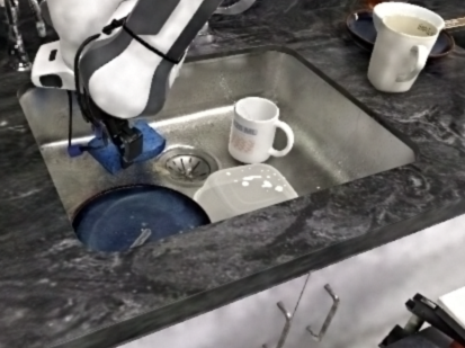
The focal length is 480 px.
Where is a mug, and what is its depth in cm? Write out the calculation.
Pixel: (401, 69)
Opposite edges: (392, 92), (412, 15)
Size in pixels = √((412 − 392)² + (92 − 15)²) = 80 px
Actual size ≈ 13.3 cm
Depth = focal length × actual size ÷ size in pixels = 480 × 13.3 ÷ 80 = 79.8 cm
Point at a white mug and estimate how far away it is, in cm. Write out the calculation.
Pixel: (262, 126)
Opposite edges: (230, 130), (291, 130)
Size in pixels = 291 − 230 = 61 px
Actual size ≈ 10.9 cm
Depth = focal length × actual size ÷ size in pixels = 480 × 10.9 ÷ 61 = 85.8 cm
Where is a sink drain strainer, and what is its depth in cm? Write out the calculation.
Pixel: (176, 169)
Opposite edges: (156, 169), (209, 169)
Size in pixels = 209 − 156 = 53 px
Actual size ≈ 10.0 cm
Depth = focal length × actual size ÷ size in pixels = 480 × 10.0 ÷ 53 = 90.6 cm
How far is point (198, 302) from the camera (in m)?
0.514
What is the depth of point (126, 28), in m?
0.451
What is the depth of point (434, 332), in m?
0.642
